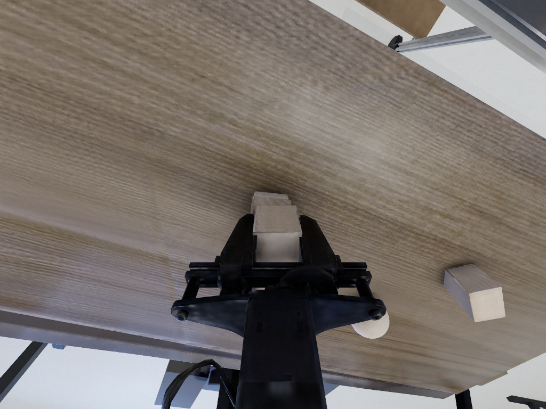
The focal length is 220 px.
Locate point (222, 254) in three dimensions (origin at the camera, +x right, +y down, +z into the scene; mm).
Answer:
(-27, 27, 118)

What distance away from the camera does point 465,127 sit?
0.529ft

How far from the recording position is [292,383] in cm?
7.1

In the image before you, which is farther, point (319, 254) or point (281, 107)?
point (281, 107)

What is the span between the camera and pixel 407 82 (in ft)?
0.477

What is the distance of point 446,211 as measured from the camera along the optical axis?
20.1 cm

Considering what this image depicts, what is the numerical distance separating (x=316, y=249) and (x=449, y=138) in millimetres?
141

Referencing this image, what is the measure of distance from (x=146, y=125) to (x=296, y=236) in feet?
0.438

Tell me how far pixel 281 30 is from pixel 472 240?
26.0cm

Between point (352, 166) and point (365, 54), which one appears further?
point (352, 166)

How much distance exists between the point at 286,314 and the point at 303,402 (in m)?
0.028

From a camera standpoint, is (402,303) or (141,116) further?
(402,303)

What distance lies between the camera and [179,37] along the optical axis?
131 mm

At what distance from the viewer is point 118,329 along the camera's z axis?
294 mm

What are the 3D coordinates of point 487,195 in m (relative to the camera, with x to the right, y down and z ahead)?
(0.191, -0.008, 0.192)

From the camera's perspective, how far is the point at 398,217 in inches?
8.00

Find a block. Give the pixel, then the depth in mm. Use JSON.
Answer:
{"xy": [484, 307], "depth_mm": 214}

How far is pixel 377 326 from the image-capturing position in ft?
0.757
